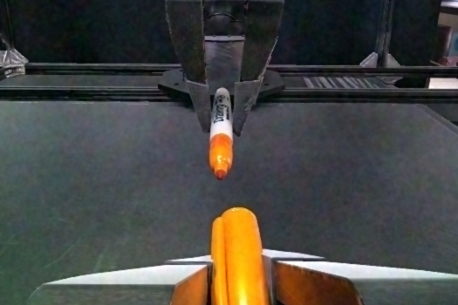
Give me the in-plane correction for aiming the gripper at the marker pen at (220,159).
[A] left by 1 cm / up by 2 cm
[B] left by 1 cm / down by 2 cm
A
Could you estimate how far the marker pen at (220,159) is from the camera?
[A] 71 cm
[B] 18 cm
[C] 28 cm
[D] 45 cm
B
